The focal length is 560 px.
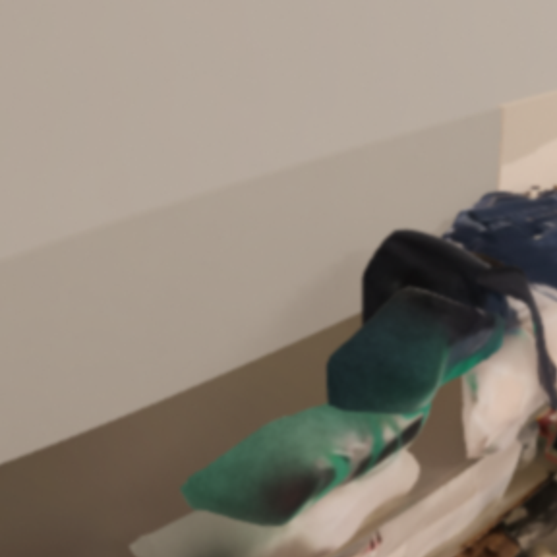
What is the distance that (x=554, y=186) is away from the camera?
1.004 metres

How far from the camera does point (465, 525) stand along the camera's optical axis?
32.35 inches

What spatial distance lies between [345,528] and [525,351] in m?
0.288

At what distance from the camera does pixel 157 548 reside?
0.525m

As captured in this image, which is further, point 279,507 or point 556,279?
point 556,279

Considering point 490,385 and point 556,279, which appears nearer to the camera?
point 490,385

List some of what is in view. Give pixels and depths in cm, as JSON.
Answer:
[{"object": "dark cloth", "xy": [455, 333], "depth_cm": 54.7}]

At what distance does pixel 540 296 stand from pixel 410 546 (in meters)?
0.420

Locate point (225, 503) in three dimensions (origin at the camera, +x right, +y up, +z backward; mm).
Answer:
(-57, -224, -524)

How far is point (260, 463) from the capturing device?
54.0 cm

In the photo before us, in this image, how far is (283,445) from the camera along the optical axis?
0.554 metres

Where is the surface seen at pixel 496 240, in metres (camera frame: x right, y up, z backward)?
(0.326, 0.053, -0.789)

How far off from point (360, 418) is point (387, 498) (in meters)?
0.096

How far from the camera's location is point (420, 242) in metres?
0.711

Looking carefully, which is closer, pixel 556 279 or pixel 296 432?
pixel 296 432

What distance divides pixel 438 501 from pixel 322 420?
0.323 m

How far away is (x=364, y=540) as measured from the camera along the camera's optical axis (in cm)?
74.4

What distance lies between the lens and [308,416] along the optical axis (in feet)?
1.887
